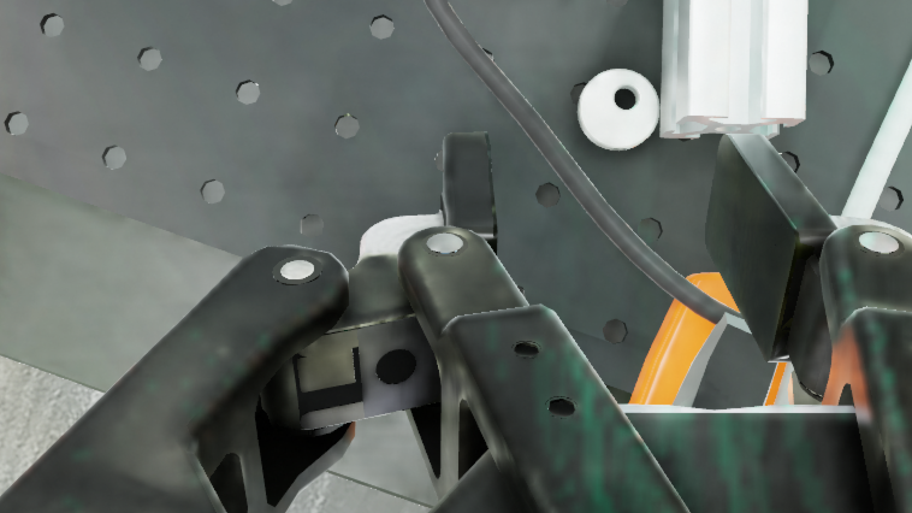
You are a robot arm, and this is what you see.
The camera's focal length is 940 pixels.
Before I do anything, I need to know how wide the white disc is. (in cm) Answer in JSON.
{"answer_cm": 1.9}
